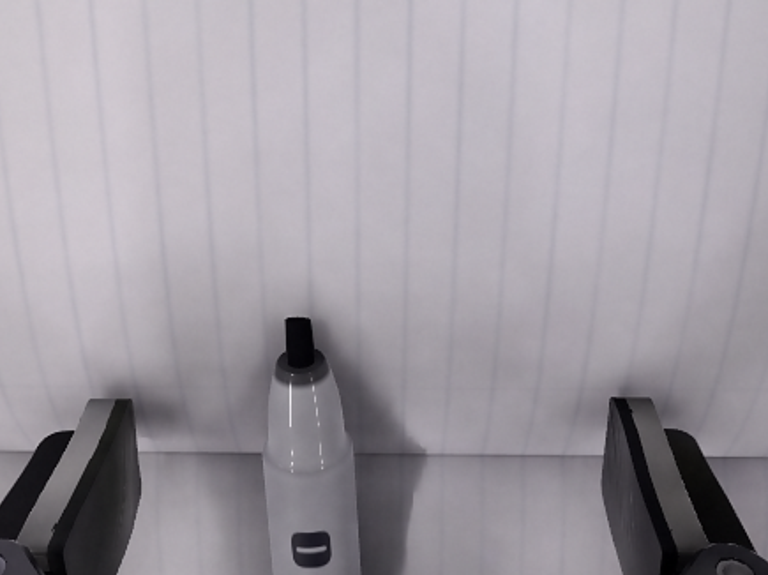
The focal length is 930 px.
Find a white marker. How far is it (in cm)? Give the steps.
Pixel: (293, 468)
Edge pixels: (263, 457), (352, 452)
Size in pixels = sqrt((352 - 263)^2 + (457 - 452)^2) = 89 px
Real size ≈ 1.6 cm
Distance from the camera = focal length * real size / size in pixels = 930 * 1.6 / 89 = 16.7 cm
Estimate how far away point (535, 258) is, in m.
0.155
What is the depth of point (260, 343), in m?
0.162
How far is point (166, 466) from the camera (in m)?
0.185
